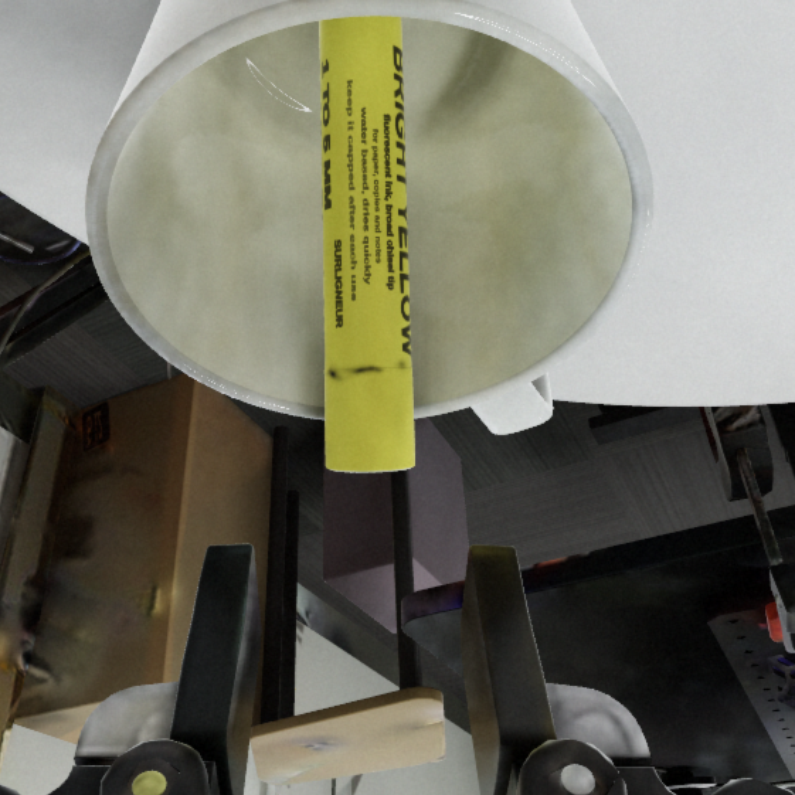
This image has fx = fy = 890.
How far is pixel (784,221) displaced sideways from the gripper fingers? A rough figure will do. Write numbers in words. Right: thirteen centimetres
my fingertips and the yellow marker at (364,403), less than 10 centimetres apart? Yes
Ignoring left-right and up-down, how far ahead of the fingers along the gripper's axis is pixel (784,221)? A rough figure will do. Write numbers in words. Fifteen centimetres
